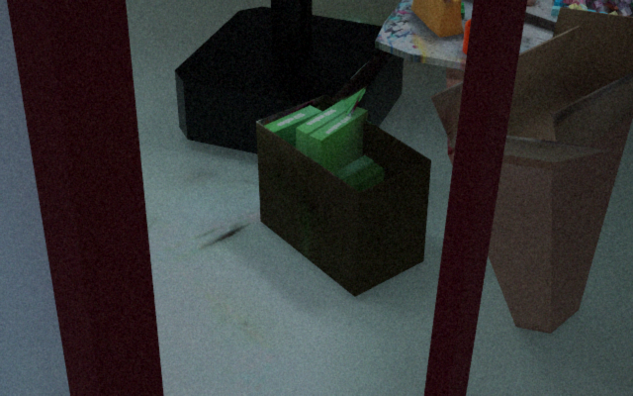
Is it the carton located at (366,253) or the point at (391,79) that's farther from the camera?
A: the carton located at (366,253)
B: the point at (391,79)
B

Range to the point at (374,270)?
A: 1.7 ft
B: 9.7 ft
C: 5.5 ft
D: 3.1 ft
B

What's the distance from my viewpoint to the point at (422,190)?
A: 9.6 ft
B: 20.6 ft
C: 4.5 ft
A

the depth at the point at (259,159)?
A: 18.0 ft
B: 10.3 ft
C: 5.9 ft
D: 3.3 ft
B

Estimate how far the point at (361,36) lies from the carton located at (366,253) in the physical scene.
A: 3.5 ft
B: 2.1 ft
A

